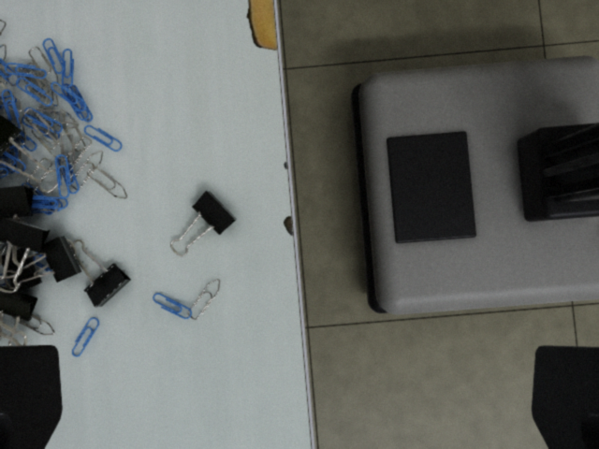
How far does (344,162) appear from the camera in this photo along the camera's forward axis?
3.435 ft

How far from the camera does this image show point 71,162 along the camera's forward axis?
0.290 metres

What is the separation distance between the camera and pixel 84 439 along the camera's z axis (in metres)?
0.289

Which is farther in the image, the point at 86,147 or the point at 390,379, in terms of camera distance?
the point at 390,379

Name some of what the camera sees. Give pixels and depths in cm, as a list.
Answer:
- black binder clip [219,215]: 28.6 cm

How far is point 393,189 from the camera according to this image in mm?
844

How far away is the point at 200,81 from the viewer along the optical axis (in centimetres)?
29.8

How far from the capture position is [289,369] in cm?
28.9

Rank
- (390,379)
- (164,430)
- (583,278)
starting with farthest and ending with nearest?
1. (390,379)
2. (583,278)
3. (164,430)

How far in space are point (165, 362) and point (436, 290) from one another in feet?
2.129

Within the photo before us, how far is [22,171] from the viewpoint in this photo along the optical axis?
28.5 cm

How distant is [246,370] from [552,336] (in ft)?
3.161

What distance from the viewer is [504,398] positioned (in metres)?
1.019

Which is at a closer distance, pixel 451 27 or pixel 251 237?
pixel 251 237

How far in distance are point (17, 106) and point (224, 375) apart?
0.222m

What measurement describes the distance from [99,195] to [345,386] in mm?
858

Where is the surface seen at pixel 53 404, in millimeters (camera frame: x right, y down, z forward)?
(-45, 33, 83)

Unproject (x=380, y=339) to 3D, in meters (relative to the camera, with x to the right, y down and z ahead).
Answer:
(0.183, 0.260, 1.029)
